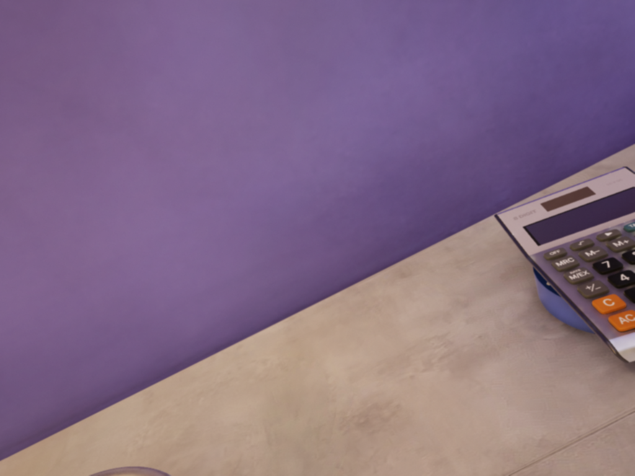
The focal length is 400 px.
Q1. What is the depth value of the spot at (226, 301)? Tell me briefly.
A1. Maybe 402 mm.

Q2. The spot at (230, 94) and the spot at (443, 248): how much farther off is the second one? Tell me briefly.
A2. 68 mm.

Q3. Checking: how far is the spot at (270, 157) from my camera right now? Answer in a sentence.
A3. It's roughly 359 mm from the lens.

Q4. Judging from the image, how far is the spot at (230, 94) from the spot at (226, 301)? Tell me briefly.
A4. Estimated: 198 mm.

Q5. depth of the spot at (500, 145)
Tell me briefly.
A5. Looks like 412 mm.

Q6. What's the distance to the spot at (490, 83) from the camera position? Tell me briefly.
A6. Around 384 mm.

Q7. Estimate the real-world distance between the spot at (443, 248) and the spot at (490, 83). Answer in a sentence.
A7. That's roughly 165 mm.

